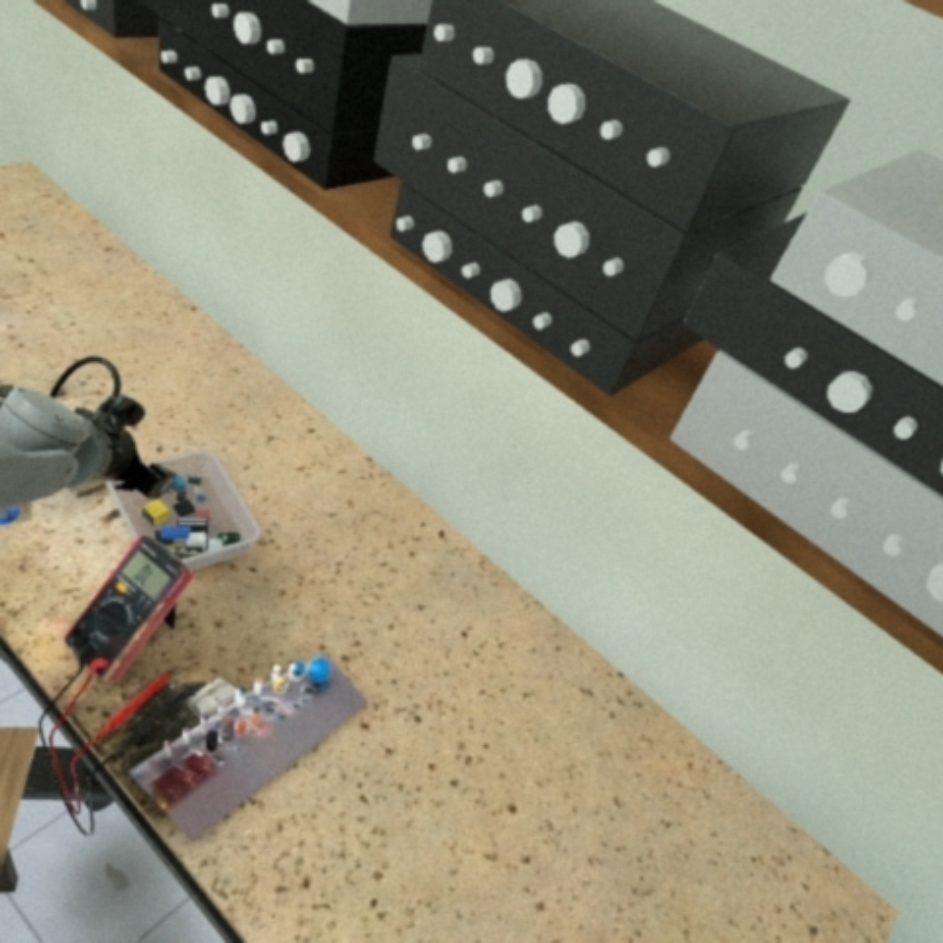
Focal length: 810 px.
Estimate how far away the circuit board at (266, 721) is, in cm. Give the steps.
Physical size ≈ 27.1 cm
Edge pixels: (159, 807), (337, 666)
Size in the image = √((337 − 159)² + (807 − 666)²) = 227 px
Depth = focal length × physical size / size in the image = 810 × 27.1 / 227 = 96.7 cm
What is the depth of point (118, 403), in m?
0.900
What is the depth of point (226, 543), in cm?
121.2
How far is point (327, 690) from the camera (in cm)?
108.3
